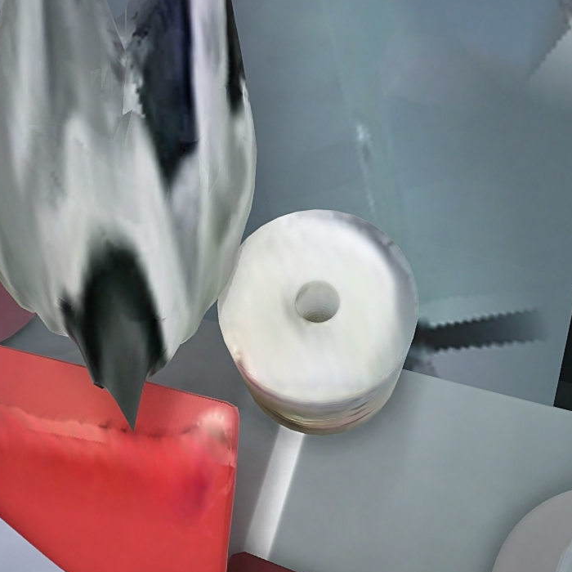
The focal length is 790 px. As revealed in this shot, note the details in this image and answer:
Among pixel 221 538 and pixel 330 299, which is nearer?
pixel 221 538

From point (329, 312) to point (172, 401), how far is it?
71 millimetres

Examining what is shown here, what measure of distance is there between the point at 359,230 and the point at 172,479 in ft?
0.32

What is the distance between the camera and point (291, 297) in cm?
25.0

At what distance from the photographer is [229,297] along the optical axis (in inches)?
9.89

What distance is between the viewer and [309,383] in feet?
0.79

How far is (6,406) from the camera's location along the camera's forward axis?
0.783ft

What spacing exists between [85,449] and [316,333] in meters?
0.08

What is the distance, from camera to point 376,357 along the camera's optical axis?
9.53 inches

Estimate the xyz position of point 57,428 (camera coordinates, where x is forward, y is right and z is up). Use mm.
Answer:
(235, -68, -43)

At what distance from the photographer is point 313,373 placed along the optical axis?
0.792 feet

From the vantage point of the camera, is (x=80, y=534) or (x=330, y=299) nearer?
(x=80, y=534)

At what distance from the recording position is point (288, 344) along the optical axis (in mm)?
245

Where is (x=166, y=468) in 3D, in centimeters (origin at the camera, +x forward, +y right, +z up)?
(23.0, -3.5, -5.3)

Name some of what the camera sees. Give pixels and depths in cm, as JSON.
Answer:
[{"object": "small white tape roll", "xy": [338, 302], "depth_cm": 25.7}]

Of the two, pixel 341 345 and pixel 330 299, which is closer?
pixel 341 345

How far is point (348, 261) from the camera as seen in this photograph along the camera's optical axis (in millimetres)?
253

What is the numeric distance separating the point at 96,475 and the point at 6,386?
40 millimetres
